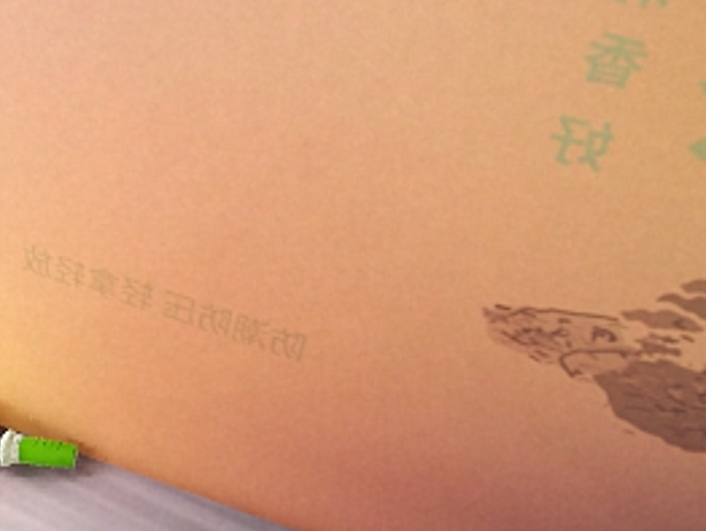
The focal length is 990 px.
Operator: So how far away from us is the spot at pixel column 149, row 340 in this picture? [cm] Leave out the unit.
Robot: 64.2
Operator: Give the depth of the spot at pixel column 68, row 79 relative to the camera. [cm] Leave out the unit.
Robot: 53.6
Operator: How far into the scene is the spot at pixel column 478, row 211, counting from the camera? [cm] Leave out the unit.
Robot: 50.4
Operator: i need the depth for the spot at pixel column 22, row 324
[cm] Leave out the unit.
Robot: 67.6
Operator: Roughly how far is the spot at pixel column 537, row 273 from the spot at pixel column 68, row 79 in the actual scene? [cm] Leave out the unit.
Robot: 27.5
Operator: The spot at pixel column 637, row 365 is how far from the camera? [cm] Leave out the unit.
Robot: 52.9
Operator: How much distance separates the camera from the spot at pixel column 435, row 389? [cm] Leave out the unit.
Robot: 58.6
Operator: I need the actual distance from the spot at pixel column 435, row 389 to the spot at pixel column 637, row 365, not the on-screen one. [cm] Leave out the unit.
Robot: 11.6
